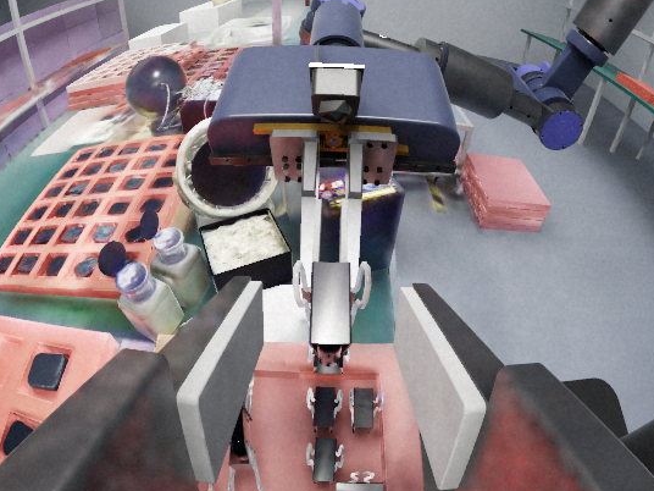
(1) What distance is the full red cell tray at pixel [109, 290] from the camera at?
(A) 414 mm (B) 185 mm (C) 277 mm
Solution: A
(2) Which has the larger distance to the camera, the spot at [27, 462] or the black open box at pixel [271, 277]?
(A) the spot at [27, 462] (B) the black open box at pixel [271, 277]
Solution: B
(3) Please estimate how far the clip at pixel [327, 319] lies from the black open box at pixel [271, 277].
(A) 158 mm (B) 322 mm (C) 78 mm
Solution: B
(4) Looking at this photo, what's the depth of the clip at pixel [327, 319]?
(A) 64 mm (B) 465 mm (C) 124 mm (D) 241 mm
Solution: C
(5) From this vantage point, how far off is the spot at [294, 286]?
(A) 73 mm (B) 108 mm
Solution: B
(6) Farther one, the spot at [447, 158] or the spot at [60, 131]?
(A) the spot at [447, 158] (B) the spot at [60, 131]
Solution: B
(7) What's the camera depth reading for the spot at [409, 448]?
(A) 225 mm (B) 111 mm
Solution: A
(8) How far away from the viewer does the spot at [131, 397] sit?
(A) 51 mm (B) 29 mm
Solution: B
